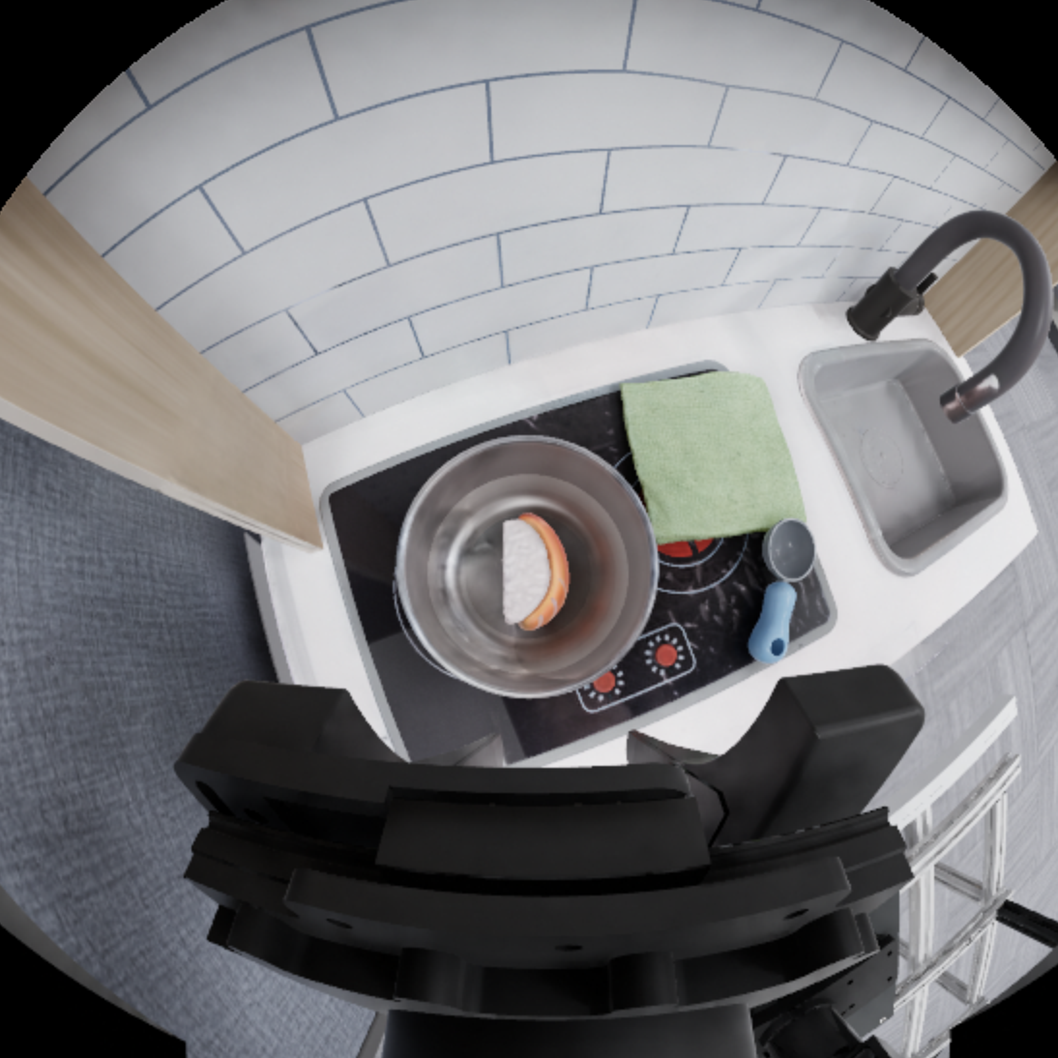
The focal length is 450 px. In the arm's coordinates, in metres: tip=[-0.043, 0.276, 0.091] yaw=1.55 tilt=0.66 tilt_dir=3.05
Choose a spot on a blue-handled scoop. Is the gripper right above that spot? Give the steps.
Blue-handled scoop: pixel (786, 538)
Going straight down, the gripper lands at: (555, 707)
Error right in the image ≈ 0.141 m
Error up in the image ≈ 0.091 m
Image right, in the arm's axes = (cos(yaw), sin(yaw)) = (cos(1.55), sin(1.55)) = (0.021, 1.000)
Image up, in the arm's axes = (-sin(yaw), cos(yaw)) = (-1.000, 0.021)
Move = error right × image right + error up × image up = 0.141 × (0.021, 1.000) + 0.091 × (-1.000, 0.021) = (-0.088, 0.143) m
New position = tip + move = (-0.043, 0.276) + (-0.088, 0.143) = (-0.131, 0.419) m
Distance to move = √((-0.088)² + 0.143²) = 0.168 m
Lined up (within 0.02 m)? 0.168 ≥ 0.02, so no
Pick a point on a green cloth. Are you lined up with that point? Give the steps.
Green cloth: pixel (726, 482)
Going straight down, the gripper lands at: (555, 707)
Error right in the image ≈ 0.102 m
Error up in the image ≈ 0.123 m
Image right, in the arm's axes = (cos(yaw), sin(yaw)) = (cos(1.55), sin(1.55)) = (0.021, 1.000)
Image up, in the arm's axes = (-sin(yaw), cos(yaw)) = (-1.000, 0.021)
Move = error right × image right + error up × image up = 0.102 × (0.021, 1.000) + 0.123 × (-1.000, 0.021) = (-0.121, 0.105) m
New position = tip + move = (-0.043, 0.276) + (-0.121, 0.105) = (-0.164, 0.381) m
Distance to move = √((-0.121)² + 0.105²) = 0.160 m
Lined up (within 0.02 m)? 0.160 ≥ 0.02, so no
